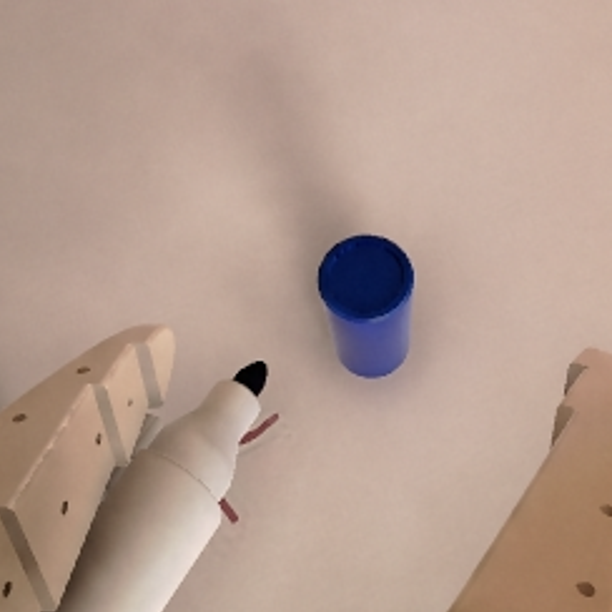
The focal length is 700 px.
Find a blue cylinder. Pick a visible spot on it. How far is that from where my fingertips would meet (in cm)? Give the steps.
Where the fingertips would meet: pixel (352, 336), depth ≈ 11.1 cm
Blue cylinder: pixel (354, 309), depth ≈ 11.7 cm
Forward = object depth − fingertip depth = 11.7 − 11.1 = 0.6 cm
Right of the fingertips ≈ 0.0 cm
Down from the fingertips ≈ -0.4 cm
Distance = √(forward² + right² + down²) = √(0.6² + 0.0² + (-0.4)²) = 0.7 cm
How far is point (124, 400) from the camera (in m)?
0.091
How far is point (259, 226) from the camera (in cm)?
16.3
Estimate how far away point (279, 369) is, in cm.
15.1
